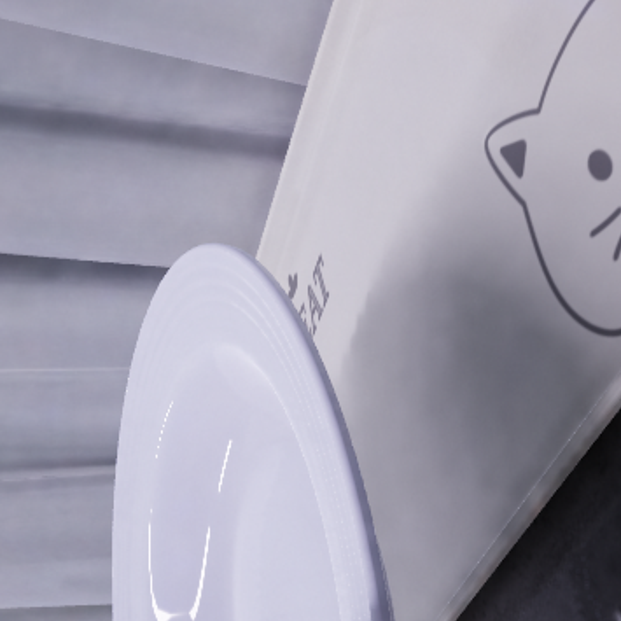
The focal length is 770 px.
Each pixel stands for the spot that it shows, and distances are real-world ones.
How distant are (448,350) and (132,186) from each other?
235mm

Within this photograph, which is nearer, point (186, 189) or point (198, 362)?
point (198, 362)

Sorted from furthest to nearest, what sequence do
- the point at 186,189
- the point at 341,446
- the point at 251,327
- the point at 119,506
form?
1. the point at 186,189
2. the point at 119,506
3. the point at 251,327
4. the point at 341,446

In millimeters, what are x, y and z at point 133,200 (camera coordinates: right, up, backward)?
(-104, 64, -459)

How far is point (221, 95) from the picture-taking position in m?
0.456

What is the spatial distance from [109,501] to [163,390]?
0.409 metres

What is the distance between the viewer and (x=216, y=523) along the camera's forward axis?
285 mm

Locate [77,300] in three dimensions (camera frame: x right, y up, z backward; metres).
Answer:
(-0.151, 0.006, -0.503)

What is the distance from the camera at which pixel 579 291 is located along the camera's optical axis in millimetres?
238

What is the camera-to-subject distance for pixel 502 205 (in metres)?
0.276

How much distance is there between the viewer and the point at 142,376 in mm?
285

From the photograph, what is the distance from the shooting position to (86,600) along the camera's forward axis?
28.54 inches

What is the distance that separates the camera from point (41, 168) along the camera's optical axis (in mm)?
433

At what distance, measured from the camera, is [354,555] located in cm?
13.3

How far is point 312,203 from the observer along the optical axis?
440mm

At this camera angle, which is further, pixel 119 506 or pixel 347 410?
pixel 347 410

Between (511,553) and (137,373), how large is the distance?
15.2cm

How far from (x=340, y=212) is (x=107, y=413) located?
11.42 inches

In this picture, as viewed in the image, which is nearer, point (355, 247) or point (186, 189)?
point (355, 247)

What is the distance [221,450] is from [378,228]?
14.2 centimetres

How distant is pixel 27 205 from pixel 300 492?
0.292 meters

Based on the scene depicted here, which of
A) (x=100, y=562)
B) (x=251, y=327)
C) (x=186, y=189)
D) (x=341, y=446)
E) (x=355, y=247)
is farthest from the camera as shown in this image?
(x=100, y=562)

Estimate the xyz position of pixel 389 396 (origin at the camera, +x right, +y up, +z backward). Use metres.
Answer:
(0.036, -0.039, -0.347)
